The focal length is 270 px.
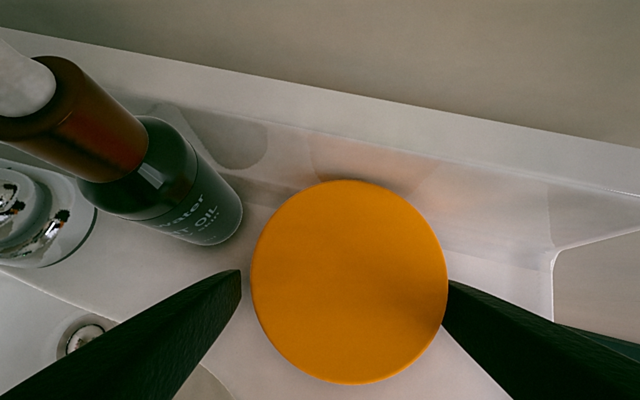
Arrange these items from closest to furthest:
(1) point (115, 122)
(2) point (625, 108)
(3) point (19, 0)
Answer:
(1) point (115, 122), (2) point (625, 108), (3) point (19, 0)

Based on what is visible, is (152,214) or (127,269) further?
(127,269)

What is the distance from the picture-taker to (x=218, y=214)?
0.388ft

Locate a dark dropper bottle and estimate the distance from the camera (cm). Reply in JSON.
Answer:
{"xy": [200, 200], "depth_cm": 10.1}

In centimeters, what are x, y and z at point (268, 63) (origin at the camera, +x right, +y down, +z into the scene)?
(-2.1, -5.4, 10.6)

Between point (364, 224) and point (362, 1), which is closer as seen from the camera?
point (362, 1)

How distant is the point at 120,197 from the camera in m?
0.079

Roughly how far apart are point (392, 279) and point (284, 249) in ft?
0.137

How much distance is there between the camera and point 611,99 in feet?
0.277

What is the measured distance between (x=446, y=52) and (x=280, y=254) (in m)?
0.088

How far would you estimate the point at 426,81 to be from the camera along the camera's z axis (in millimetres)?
96

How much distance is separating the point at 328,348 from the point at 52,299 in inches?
12.41

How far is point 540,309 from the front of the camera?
13.0cm

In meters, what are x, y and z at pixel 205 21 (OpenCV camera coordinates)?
(-0.041, -0.064, 0.095)

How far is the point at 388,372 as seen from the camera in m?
0.088

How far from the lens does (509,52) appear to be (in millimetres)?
79

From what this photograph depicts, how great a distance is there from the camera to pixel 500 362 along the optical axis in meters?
0.077

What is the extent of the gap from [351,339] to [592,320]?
758 millimetres
